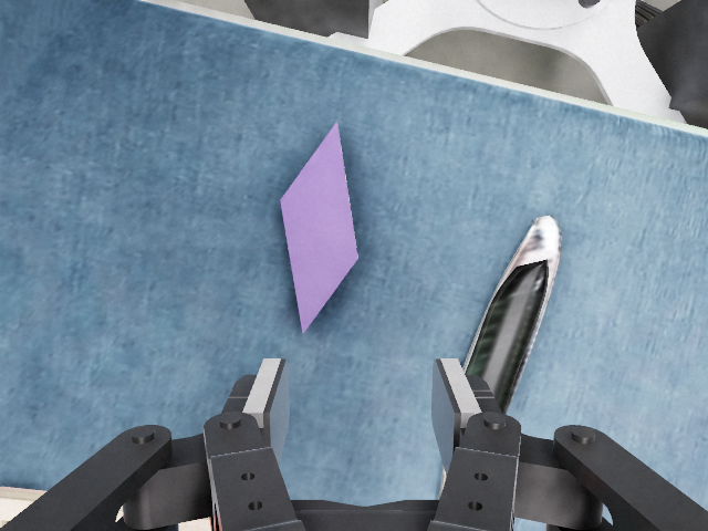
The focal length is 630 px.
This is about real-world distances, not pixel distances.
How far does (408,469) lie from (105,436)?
0.389ft

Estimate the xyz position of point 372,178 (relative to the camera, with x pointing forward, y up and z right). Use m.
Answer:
(0.233, 0.032, 0.007)

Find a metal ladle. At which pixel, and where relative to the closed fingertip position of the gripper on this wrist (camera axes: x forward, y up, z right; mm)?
[509,315], offset (44, 20, 55)

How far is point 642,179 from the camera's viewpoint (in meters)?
0.232

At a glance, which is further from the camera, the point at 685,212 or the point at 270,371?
the point at 685,212

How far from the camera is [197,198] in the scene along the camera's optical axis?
235mm

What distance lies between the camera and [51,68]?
0.231m

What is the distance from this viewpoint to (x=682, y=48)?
0.735 metres

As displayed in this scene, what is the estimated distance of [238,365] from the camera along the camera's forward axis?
0.791ft

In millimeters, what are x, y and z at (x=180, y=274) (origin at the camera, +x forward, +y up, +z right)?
(238, -4, -66)

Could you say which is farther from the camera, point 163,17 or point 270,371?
point 163,17

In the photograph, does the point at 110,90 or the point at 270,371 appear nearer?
the point at 270,371

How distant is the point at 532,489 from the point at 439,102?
143 mm

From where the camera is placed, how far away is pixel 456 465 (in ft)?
0.388

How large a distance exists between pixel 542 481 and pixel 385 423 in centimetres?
11.0

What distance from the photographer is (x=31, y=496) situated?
9.54 inches

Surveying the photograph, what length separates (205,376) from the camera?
0.793 feet

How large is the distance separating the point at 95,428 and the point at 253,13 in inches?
23.93
